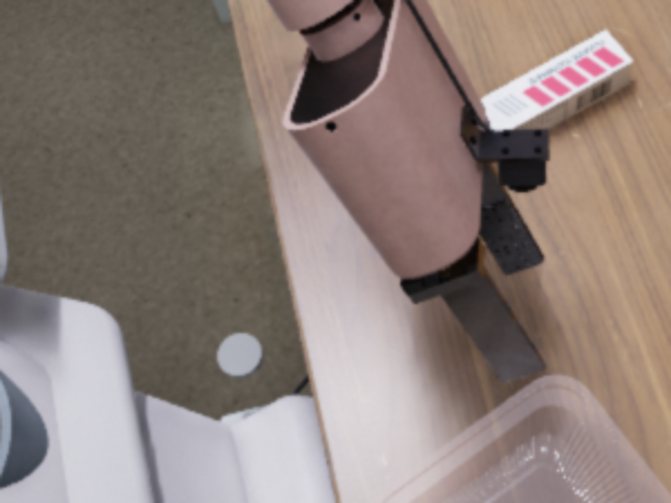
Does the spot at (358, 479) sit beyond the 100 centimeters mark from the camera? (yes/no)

No.

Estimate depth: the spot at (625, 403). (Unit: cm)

Around 67.6 centimeters.

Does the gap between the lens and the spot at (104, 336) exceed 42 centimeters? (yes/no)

Yes.

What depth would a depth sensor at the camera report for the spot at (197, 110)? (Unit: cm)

Around 188.6 centimeters.

